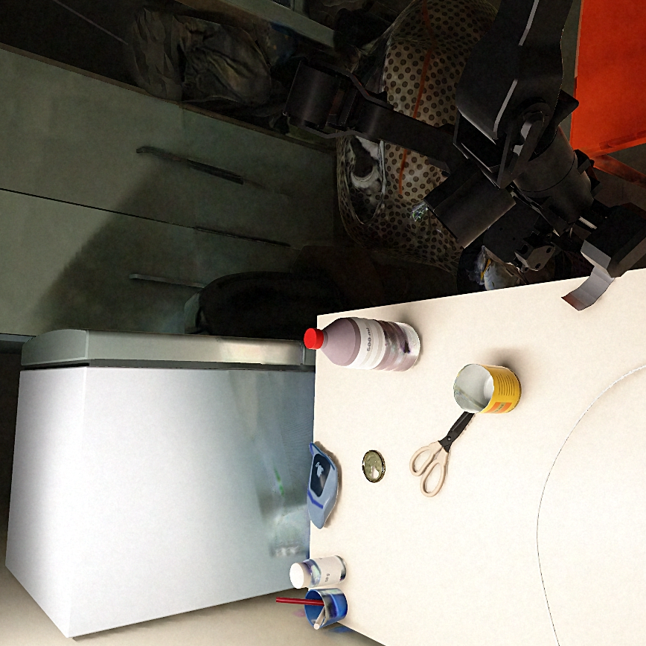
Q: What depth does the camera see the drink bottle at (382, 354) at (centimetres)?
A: The camera is 93 centimetres from the drink bottle at (382, 354).
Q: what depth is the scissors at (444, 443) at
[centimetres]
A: Estimated at 92 centimetres.
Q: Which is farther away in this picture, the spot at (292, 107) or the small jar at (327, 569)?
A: The small jar at (327, 569) is the farther one.
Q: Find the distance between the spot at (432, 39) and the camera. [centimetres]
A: It's roughly 155 centimetres from the lens.
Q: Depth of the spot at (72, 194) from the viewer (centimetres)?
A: Somewhere near 176 centimetres.
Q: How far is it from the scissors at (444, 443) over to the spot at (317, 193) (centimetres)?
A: roughly 155 centimetres
